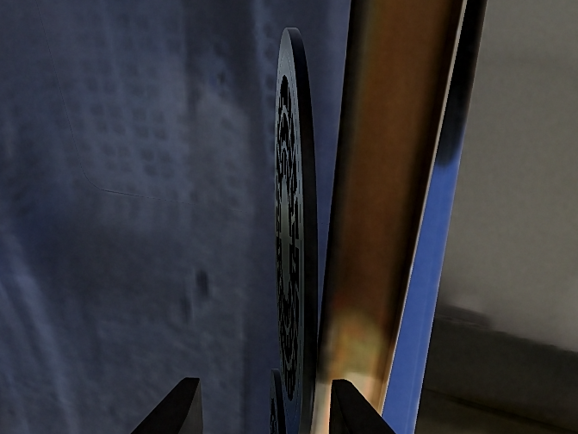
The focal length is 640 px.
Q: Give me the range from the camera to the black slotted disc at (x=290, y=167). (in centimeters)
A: Around 14.3 centimeters.
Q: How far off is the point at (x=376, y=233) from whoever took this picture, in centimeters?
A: Around 11.6 centimeters.
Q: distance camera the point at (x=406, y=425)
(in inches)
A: Around 10.6 inches.
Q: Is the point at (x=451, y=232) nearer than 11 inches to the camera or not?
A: No.
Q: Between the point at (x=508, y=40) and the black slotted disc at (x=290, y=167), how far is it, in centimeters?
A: Around 32.3 centimeters.
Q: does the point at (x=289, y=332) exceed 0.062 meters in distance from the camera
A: Yes.
